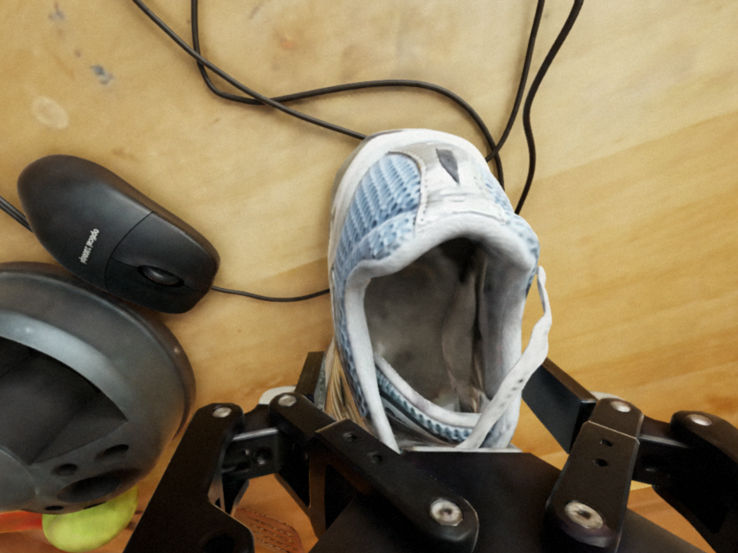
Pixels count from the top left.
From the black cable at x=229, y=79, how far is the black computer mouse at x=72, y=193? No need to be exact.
9cm
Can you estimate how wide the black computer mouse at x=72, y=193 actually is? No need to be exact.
6cm
